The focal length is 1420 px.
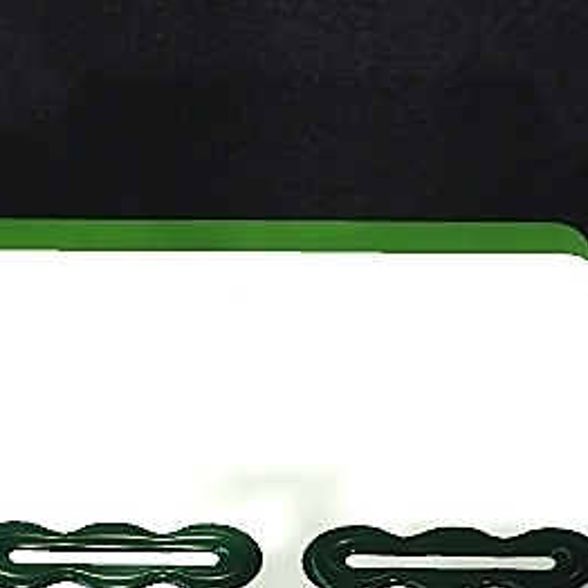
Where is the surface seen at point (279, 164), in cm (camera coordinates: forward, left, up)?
(14.0, 0.1, 1.3)

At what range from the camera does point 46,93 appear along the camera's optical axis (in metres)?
0.133

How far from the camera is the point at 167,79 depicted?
0.437ft

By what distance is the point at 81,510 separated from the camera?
0.275ft

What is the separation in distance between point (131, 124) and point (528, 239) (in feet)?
0.171

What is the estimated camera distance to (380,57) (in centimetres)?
13.3

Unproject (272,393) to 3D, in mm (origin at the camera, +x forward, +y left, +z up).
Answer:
(83, 1, -6)

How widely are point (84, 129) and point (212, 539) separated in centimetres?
6.0

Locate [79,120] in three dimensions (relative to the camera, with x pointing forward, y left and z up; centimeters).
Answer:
(13.5, 2.1, 1.7)

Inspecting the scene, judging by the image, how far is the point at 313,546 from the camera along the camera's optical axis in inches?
3.41

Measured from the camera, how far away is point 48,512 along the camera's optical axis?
8.4 cm

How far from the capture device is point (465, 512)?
0.085 meters

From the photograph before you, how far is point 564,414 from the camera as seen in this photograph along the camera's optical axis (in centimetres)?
8.3

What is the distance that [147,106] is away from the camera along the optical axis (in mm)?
135
